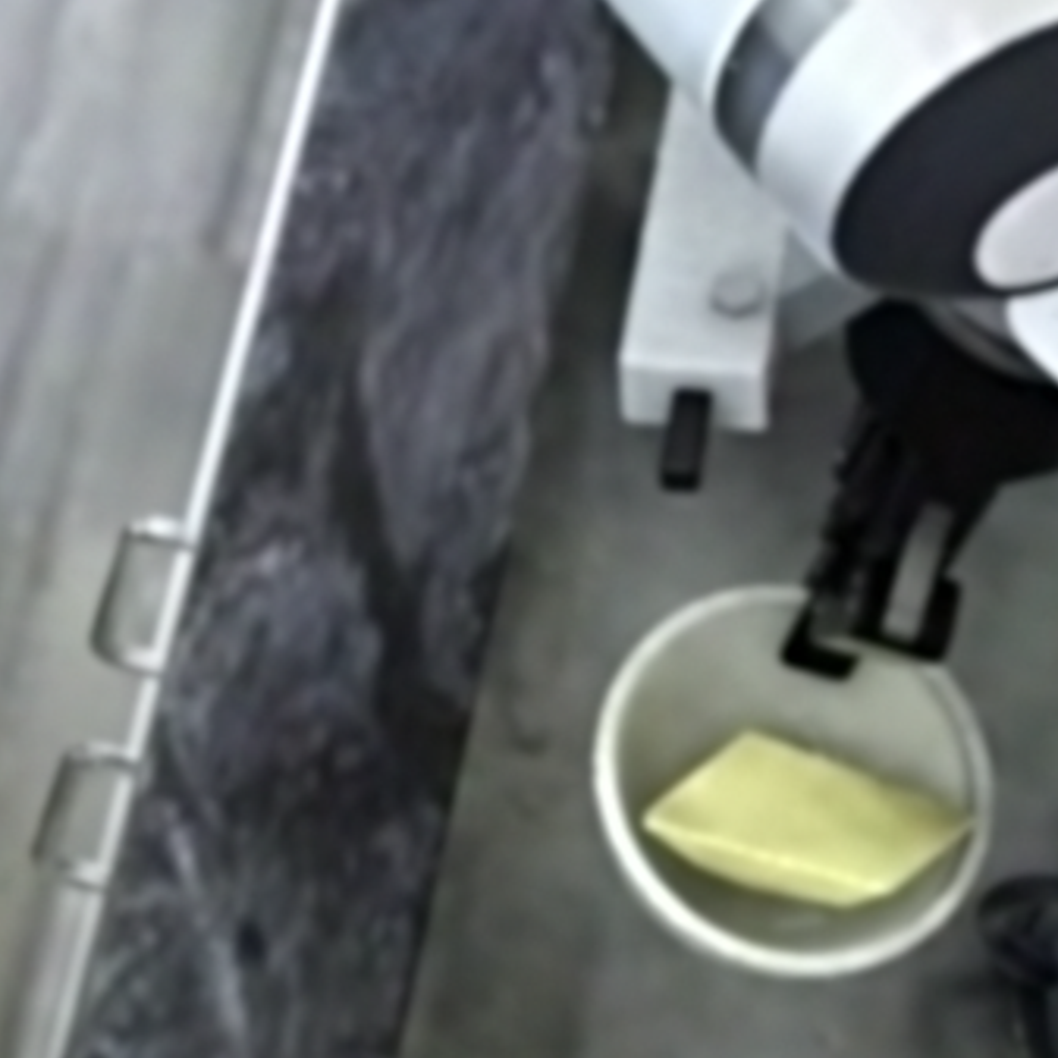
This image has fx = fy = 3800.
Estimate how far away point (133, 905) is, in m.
1.04
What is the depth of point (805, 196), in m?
0.82
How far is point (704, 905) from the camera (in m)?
1.10
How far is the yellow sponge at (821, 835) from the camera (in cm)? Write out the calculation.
Actual span ≈ 6.8 cm
Endpoints: (685, 785), (916, 870)
Span in the image = √((916 - 685)² + (870 - 785)²) = 246 px
Depth = focal length × actual span / span in the image = 3800 × 6.8 / 246 = 105.0 cm
